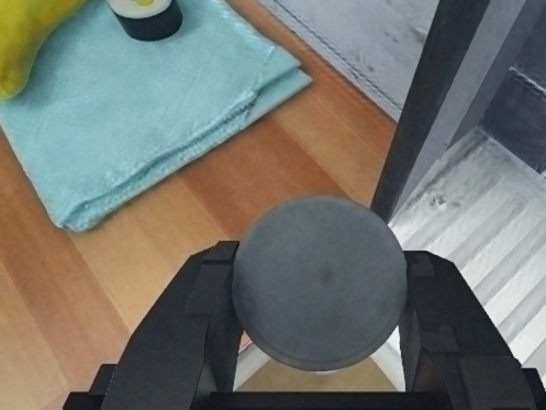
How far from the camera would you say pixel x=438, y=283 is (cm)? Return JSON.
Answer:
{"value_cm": 9.5}
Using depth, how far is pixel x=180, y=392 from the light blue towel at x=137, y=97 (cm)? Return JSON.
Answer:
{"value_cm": 19.7}
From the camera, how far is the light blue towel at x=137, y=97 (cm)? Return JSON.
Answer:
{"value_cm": 24.3}
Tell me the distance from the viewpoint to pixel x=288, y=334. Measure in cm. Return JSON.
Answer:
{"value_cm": 9.9}
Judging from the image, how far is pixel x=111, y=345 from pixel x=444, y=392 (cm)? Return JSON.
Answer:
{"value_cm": 16.6}
